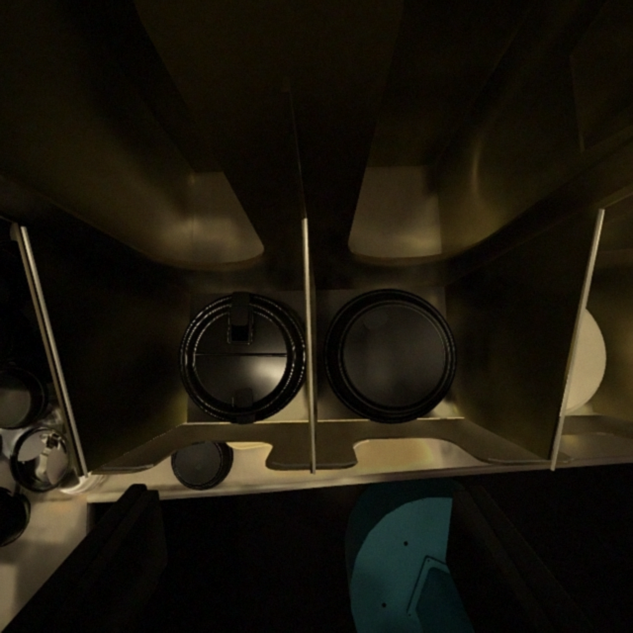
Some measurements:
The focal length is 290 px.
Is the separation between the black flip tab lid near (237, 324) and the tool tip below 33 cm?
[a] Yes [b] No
[a] Yes

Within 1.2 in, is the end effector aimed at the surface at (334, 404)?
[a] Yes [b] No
[b] No

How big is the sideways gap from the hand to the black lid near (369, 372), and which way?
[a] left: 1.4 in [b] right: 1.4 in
[b] right: 1.4 in

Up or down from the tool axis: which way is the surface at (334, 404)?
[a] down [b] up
[a] down

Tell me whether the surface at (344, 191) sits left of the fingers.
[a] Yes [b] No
[b] No

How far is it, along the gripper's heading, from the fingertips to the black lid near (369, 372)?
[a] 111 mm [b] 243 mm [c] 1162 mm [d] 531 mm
[a] 111 mm

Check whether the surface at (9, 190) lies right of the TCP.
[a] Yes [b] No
[b] No

